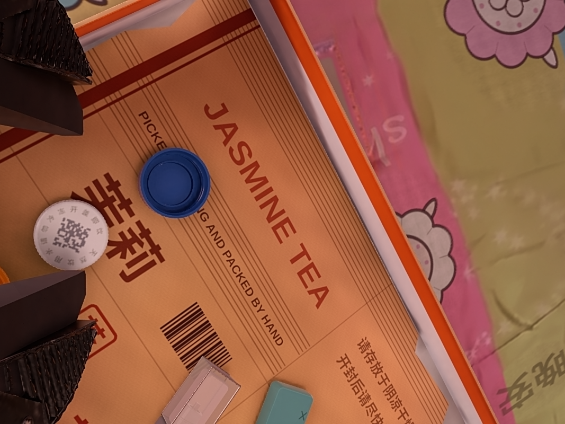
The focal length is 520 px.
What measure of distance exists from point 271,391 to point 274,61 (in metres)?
0.169

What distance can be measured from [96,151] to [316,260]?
125 millimetres

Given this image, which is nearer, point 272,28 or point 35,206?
point 35,206

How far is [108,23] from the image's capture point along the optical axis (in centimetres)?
21.8

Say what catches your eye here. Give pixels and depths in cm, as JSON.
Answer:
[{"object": "white bottle cap", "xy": [67, 243], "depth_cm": 21.9}, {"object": "blue bottle cap", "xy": [164, 173], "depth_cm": 24.6}]

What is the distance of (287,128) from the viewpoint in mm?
274

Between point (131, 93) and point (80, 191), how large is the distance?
0.167 ft

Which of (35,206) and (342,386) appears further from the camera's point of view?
(342,386)

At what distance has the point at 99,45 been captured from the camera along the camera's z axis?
235 mm

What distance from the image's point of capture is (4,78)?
12.9 cm

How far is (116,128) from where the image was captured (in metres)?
0.239

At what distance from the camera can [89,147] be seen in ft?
0.768

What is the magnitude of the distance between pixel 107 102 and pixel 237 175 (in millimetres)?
70

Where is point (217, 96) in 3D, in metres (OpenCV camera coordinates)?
(-0.032, -0.057, 0.258)

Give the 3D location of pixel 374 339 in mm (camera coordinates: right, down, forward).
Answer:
(52, 73, 297)

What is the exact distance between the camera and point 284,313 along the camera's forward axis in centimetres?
27.4

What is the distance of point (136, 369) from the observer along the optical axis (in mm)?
244
